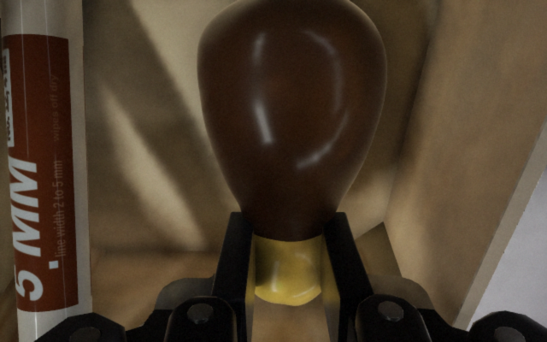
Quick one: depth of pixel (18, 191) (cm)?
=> 9 centimetres
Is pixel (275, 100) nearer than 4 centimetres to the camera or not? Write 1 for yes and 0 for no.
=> 0
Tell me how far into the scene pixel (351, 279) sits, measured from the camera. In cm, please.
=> 9 centimetres
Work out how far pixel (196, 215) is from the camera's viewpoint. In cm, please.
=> 15 centimetres
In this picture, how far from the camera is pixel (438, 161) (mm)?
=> 108 millimetres
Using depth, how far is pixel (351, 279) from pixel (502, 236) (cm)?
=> 3 centimetres
